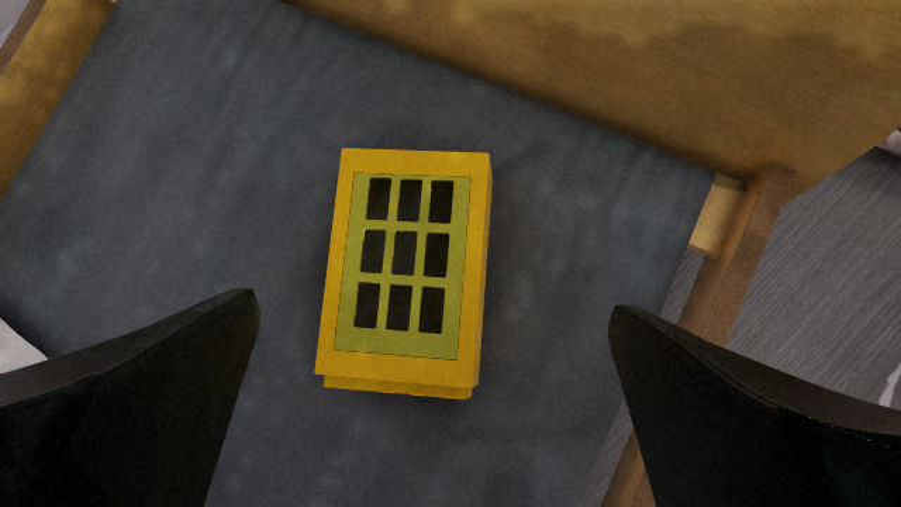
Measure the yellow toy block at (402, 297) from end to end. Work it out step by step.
Physical size ≈ 9.9 cm
Edges: (394, 392), (416, 150)
Size in pixels = √((416 − 394)² + (392 − 150)²) = 243 px
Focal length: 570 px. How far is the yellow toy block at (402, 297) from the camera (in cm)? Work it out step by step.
Depth = focal length × physical size / size in pixels = 570 × 9.9 / 243 = 23.2 cm
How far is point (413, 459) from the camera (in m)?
0.256
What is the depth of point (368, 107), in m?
0.284
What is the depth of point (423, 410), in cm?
25.9
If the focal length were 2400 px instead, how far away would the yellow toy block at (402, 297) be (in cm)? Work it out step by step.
Depth = focal length × physical size / size in pixels = 2400 × 9.9 / 243 = 97.8 cm
